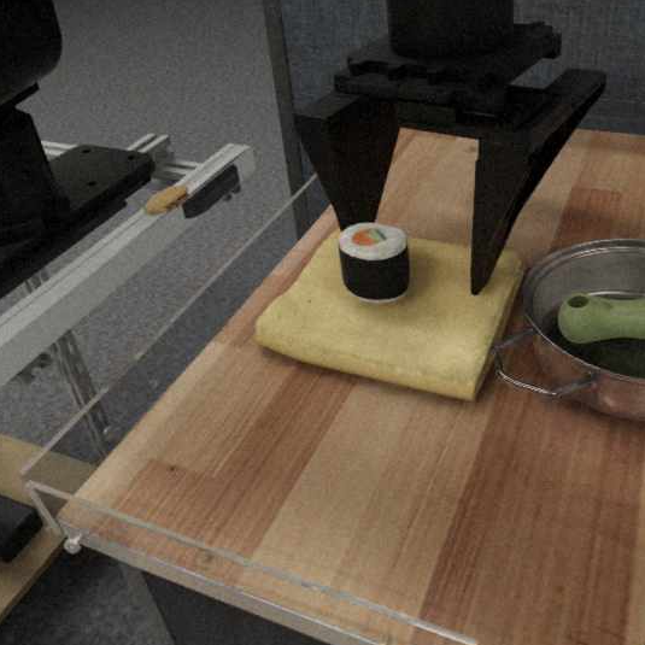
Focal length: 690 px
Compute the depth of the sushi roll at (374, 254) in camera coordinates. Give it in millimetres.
307
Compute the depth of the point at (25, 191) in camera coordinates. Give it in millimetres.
400
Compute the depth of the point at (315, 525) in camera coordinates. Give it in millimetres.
245
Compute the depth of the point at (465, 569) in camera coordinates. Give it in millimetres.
225
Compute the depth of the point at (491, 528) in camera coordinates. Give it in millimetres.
235
